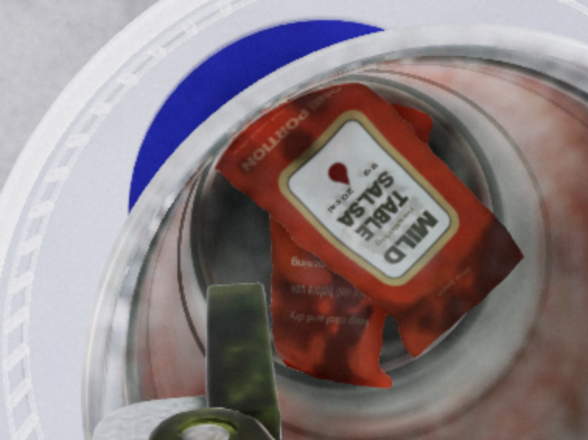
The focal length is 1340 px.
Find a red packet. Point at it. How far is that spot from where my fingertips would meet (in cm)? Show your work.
Where the fingertips would meet: pixel (443, 340), depth ≈ 17.4 cm
Red packet: pixel (330, 201), depth ≈ 26.8 cm
Ahead = object depth − fingertip depth = 26.8 − 17.4 = 9.4 cm
Right of the fingertips ≈ -0.9 cm
Down from the fingertips ≈ -2.7 cm
Total distance = √(ahead² + right² + down²) = √(9.4² + (-0.9)² + (-2.7)²) = 9.8 cm
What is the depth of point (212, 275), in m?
0.291
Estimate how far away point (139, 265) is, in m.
0.177
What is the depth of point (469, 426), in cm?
26.2
